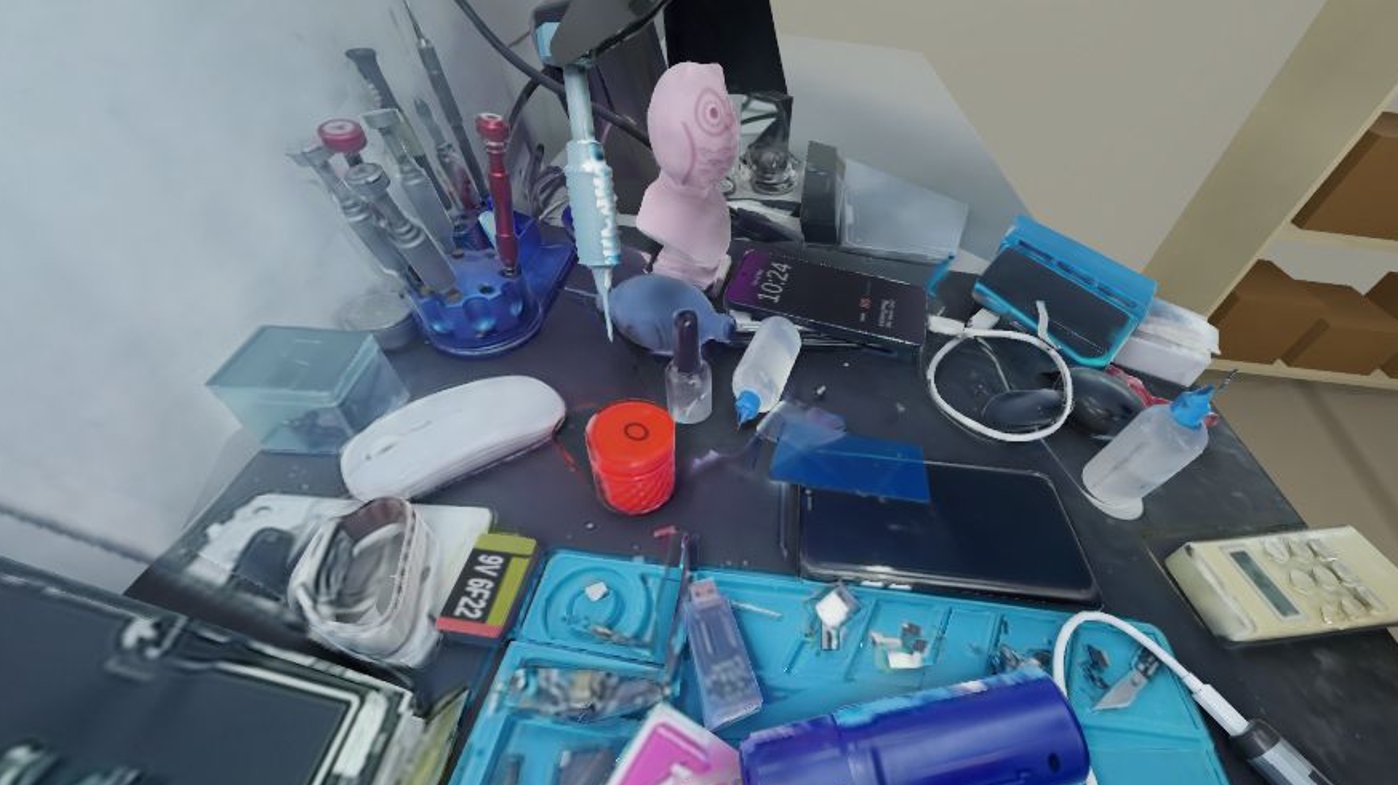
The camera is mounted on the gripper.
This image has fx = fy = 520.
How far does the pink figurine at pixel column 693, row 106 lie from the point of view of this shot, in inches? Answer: 13.3
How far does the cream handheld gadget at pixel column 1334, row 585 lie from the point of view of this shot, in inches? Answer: 10.1
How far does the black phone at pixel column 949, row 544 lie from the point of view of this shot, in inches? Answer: 10.5
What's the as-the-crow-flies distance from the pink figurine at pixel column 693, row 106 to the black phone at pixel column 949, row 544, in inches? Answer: 12.3
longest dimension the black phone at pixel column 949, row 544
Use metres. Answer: 0.149
